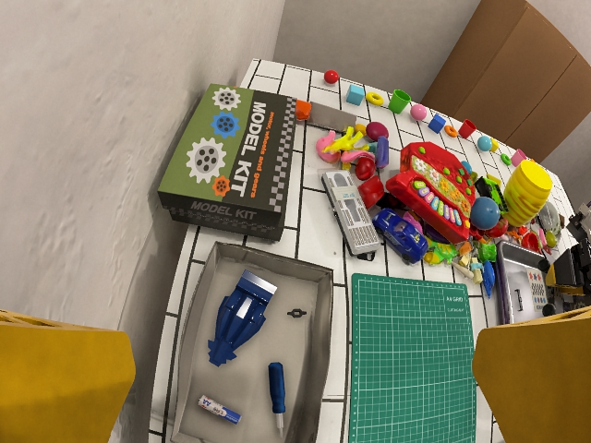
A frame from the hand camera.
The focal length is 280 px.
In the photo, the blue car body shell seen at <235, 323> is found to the left of the gripper.
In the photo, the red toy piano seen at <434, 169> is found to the right of the gripper.
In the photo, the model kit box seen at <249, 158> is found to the left of the gripper.
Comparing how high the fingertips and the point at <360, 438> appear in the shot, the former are higher.
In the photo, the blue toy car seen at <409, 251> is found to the right of the gripper.
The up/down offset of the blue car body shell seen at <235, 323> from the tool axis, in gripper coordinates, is 3.4 inches down.
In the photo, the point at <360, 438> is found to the right of the gripper.
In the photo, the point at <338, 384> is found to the right of the gripper.
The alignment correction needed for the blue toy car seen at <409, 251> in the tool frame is 6.5 inches right and 0.8 inches down.
